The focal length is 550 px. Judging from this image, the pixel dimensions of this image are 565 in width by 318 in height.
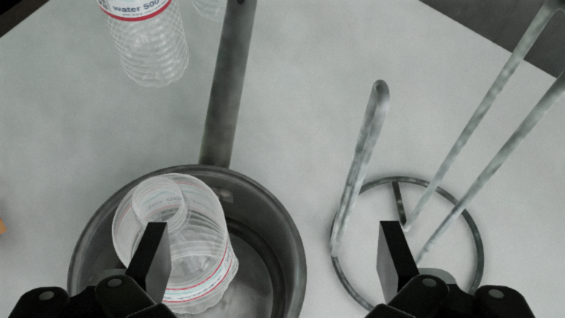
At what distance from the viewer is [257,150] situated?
49.1 centimetres

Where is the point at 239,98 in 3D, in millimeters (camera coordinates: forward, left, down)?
(413, 32, -46)

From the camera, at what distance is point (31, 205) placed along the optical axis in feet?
1.513

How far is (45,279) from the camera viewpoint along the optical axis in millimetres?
434

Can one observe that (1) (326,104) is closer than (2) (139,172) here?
No

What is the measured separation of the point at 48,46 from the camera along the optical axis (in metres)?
0.537

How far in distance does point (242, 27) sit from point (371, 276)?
22.1 cm

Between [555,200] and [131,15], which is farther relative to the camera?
[555,200]

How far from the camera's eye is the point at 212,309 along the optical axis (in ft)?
1.378

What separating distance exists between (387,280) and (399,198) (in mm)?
283

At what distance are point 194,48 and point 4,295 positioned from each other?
275 mm

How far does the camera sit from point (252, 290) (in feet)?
1.403

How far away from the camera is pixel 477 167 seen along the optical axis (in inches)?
19.26

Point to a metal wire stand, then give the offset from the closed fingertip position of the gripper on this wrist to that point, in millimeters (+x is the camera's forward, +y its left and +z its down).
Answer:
(376, 118), offset (23, -45, -48)

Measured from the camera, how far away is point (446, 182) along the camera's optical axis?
48.2 centimetres

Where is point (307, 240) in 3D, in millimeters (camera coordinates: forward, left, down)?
(454, -21, 67)

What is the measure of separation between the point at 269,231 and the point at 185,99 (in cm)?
16.5

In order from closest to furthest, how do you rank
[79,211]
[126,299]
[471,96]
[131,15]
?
[126,299], [131,15], [79,211], [471,96]
